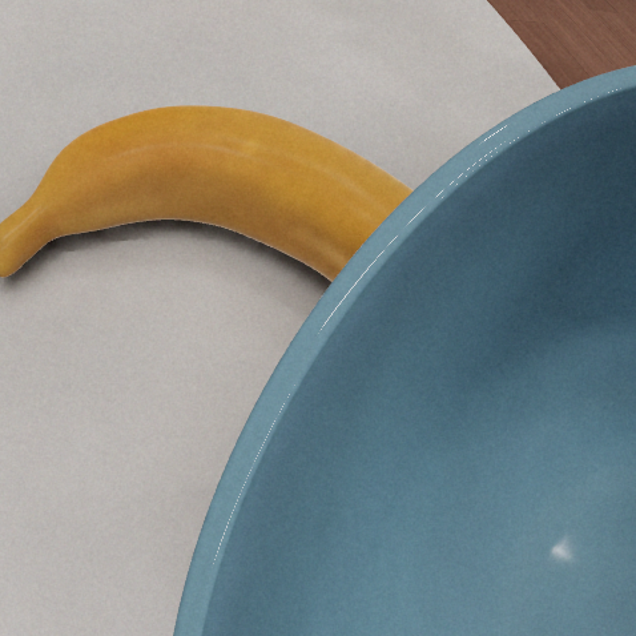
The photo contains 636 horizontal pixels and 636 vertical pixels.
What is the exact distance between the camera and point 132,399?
174 mm

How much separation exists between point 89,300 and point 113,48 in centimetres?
16.5

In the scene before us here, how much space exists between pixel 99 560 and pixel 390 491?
96mm

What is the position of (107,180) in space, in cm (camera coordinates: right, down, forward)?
(-6.9, -4.7, 18.6)

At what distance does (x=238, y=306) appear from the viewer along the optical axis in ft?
0.64

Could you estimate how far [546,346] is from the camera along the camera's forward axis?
0.10 meters

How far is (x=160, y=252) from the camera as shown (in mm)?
206

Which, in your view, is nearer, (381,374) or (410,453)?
(381,374)

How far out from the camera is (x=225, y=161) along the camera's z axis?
0.598 ft

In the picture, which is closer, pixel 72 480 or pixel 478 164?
pixel 478 164

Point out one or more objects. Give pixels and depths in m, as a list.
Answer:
- yellow banana (242, 148): 0.182 m

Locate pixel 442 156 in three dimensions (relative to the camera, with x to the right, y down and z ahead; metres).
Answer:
(0.054, -0.068, 0.244)

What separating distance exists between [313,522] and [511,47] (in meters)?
0.31

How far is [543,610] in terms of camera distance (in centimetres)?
10.7

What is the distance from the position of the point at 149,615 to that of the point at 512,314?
0.12m

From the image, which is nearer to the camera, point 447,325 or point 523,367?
point 447,325

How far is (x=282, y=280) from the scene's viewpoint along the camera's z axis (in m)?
0.20

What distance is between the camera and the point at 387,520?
0.318 ft
